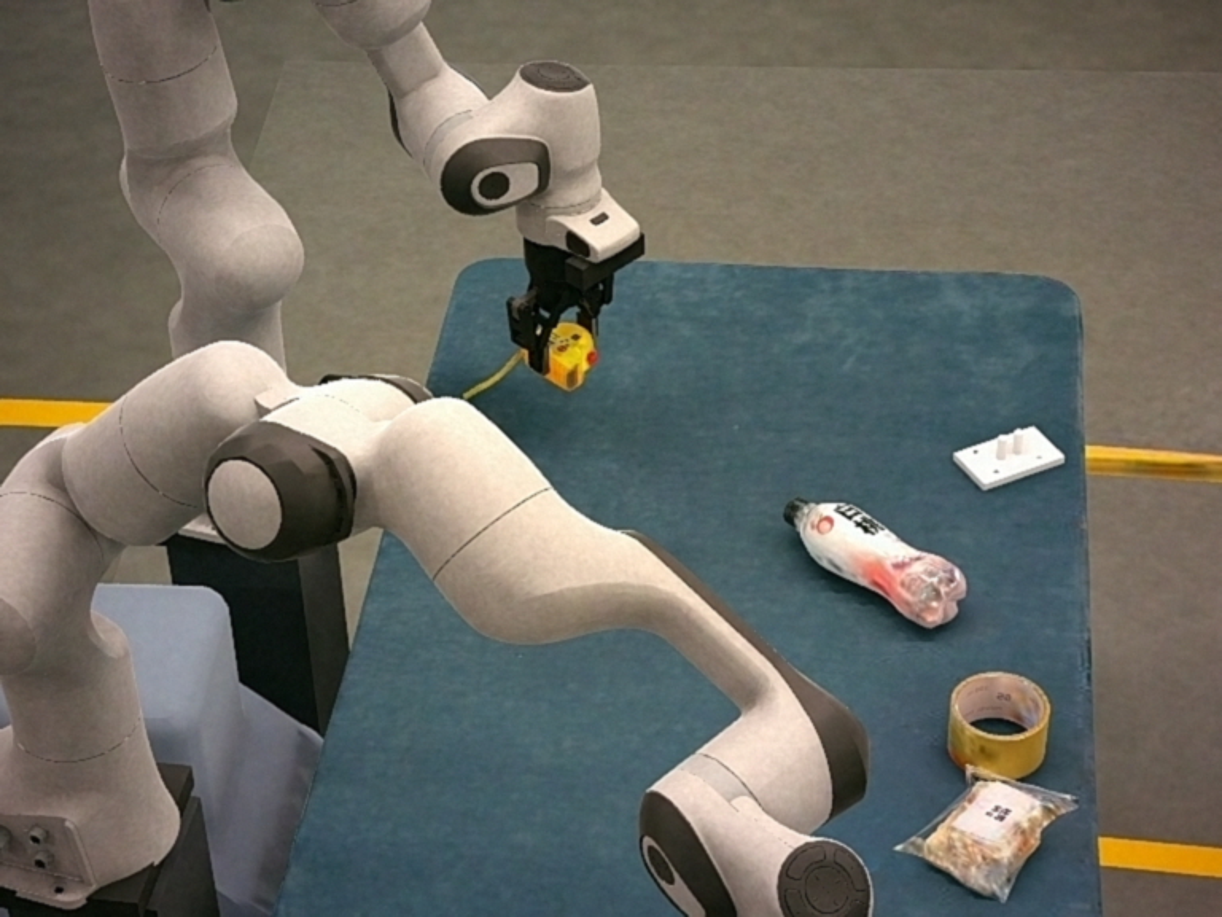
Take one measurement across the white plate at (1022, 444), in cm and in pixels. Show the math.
Real size ≈ 4.9 cm
Opposite edges: (1000, 434), (1016, 479)
Apparent size = √((1016 - 1000)² + (479 - 434)²) = 48 px
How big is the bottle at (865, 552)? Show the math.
Real size ≈ 19.0 cm
Opposite edges: (799, 514), (956, 606)
Apparent size = √((956 - 799)² + (606 - 514)²) = 182 px
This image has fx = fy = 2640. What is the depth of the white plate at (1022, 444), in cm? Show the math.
Depth = focal length × real size / apparent size = 2640 × 4.9 / 48 = 269.5 cm
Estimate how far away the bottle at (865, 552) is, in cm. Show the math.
Depth = focal length × real size / apparent size = 2640 × 19.0 / 182 = 275.6 cm
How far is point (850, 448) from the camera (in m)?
2.813
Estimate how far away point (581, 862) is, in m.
2.350
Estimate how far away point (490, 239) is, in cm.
453.6
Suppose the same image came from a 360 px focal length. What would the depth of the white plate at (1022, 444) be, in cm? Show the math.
Depth = focal length × real size / apparent size = 360 × 4.9 / 48 = 36.8 cm
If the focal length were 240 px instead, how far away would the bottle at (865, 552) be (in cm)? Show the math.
Depth = focal length × real size / apparent size = 240 × 19.0 / 182 = 25.1 cm
